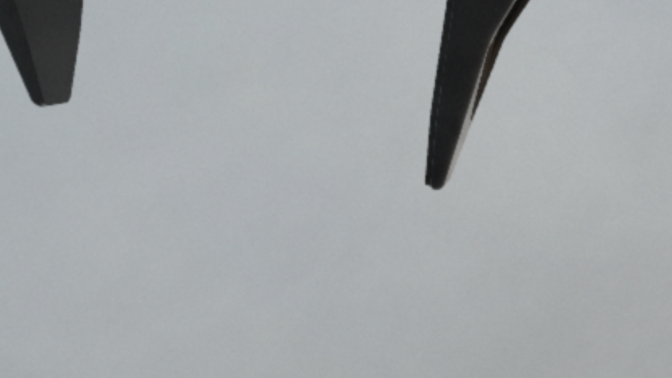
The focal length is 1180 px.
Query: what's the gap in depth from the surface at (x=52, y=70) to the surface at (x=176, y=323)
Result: 24.8 cm
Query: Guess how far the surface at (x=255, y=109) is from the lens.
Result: 49.8 cm
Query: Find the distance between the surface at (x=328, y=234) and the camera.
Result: 47.8 cm
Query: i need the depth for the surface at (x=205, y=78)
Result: 50.4 cm
